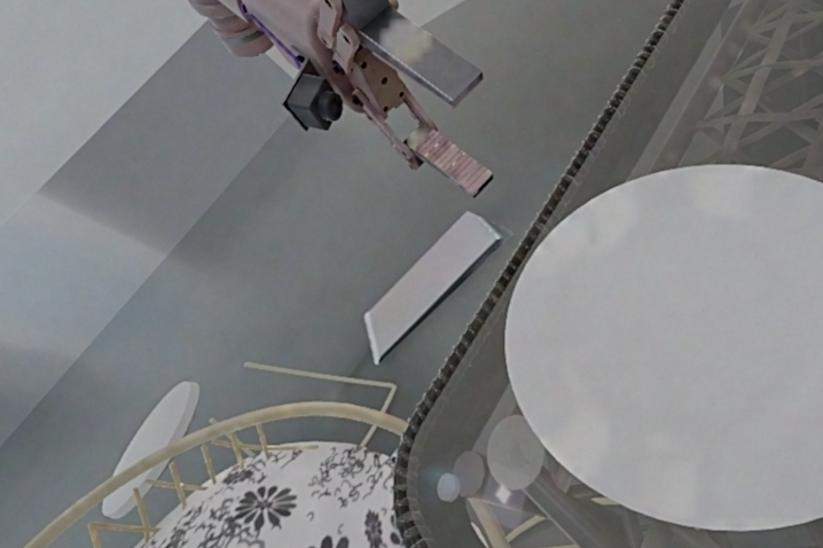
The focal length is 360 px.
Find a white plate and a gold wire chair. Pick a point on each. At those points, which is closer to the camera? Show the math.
White plate: pixel (794, 325), depth ≈ 13.3 cm
Gold wire chair: pixel (202, 436), depth ≈ 40.6 cm
Depths: 13.3 < 40.6
Closer: white plate
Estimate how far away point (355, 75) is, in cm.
22.3
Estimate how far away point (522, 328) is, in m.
0.196
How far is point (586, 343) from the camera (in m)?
0.178
